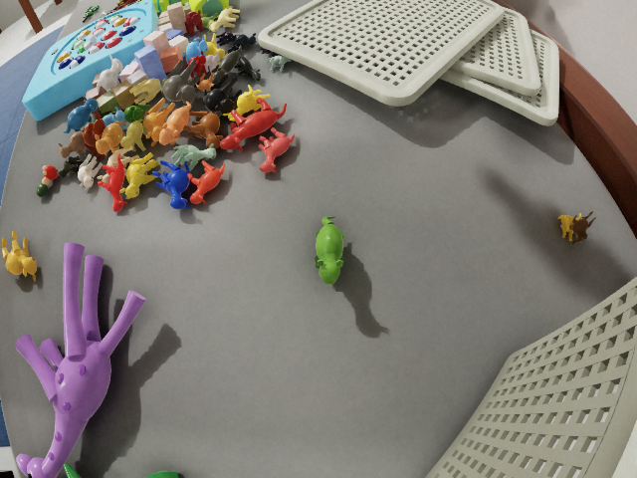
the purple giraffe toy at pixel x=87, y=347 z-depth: 0.141m
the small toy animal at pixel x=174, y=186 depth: 0.199m
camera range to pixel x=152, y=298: 0.180m
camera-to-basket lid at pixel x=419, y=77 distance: 0.223m
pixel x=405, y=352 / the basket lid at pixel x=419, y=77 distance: 0.207m
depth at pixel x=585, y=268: 0.194m
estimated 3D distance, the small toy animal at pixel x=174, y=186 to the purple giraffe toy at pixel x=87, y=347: 0.120m
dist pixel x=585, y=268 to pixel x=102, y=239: 0.385m
